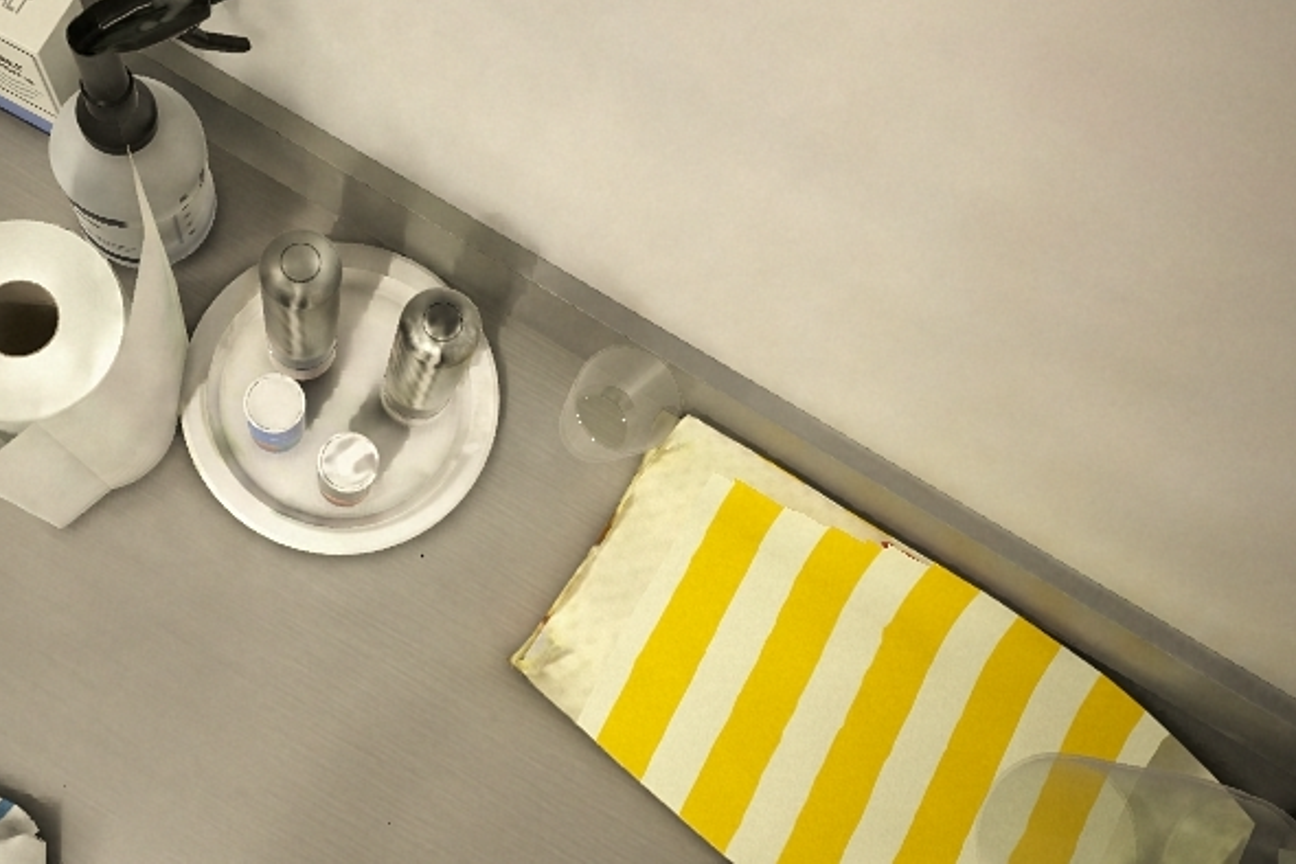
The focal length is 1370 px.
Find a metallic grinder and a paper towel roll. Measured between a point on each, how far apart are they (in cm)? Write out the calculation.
Metallic grinder: pixel (310, 266), depth ~ 79.6 cm
Paper towel roll: pixel (31, 308), depth ~ 76.6 cm
Gap in the image plane ~ 15.5 cm
Depth gap = 79.6 - 76.6 = 3.0 cm
Distance = sqrt(gap in the image plane**2 + depth gap**2) = sqrt(15.5**2 + 3.0**2) = 15.8 cm
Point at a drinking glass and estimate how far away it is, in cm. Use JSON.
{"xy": [648, 402], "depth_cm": 97.4}
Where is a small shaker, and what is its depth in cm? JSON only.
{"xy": [358, 465], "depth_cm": 90.8}
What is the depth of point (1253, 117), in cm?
46.8
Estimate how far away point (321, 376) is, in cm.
100.6
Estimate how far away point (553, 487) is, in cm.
101.3
